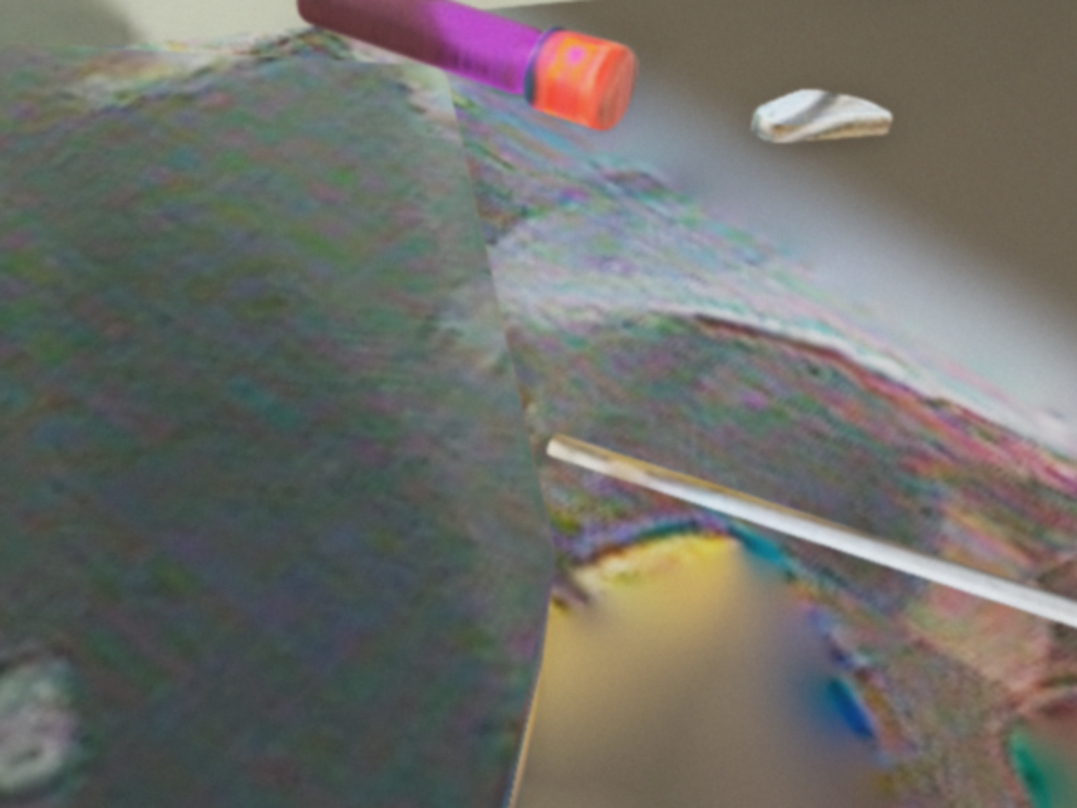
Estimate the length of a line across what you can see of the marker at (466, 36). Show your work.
Actual size ≈ 1.7 cm
Opposite edges: (455, 74), (475, 7)
Size in the image = √((475 − 455)² + (74 − 7)²) = 70 px
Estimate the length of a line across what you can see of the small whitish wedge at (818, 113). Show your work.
Actual size ≈ 3.0 cm
Opposite edges: (753, 119), (882, 109)
Size in the image = √((882 − 753)² + (119 − 109)²) = 129 px
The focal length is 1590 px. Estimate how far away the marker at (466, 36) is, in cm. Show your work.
Depth = focal length × actual size ÷ size in the image = 1590 × 1.7 ÷ 70 = 38.6 cm
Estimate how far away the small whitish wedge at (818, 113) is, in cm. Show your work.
Depth = focal length × actual size ÷ size in the image = 1590 × 3.0 ÷ 129 = 37.0 cm
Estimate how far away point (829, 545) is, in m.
0.289
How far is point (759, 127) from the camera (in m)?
0.376
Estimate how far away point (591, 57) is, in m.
0.368
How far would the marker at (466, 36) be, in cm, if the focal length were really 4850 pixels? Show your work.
Depth = focal length × actual size ÷ size in the image = 4850 × 1.7 ÷ 70 = 117.8 cm
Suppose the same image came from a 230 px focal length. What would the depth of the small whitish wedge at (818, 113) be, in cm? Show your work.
Depth = focal length × actual size ÷ size in the image = 230 × 3.0 ÷ 129 = 5.3 cm
